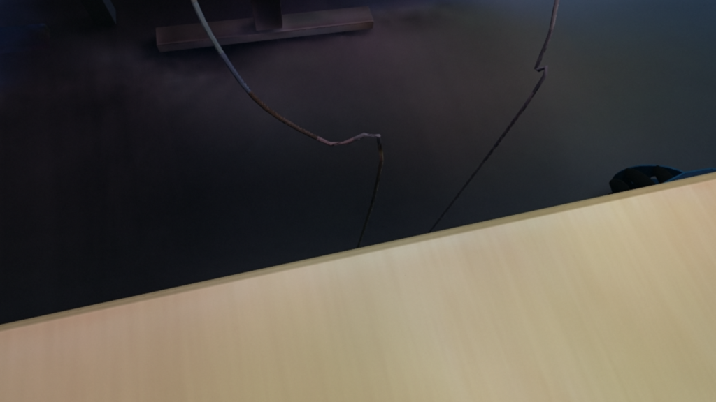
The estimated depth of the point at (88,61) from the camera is 114.4 centimeters.
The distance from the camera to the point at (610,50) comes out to 135.5 centimeters.
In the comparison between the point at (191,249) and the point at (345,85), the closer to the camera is the point at (191,249).
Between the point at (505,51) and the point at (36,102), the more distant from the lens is the point at (505,51).
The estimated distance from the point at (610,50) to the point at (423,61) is 64.3 centimeters.
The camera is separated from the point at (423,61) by 126.0 centimeters.
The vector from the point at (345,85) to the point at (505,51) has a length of 54.0 centimeters.
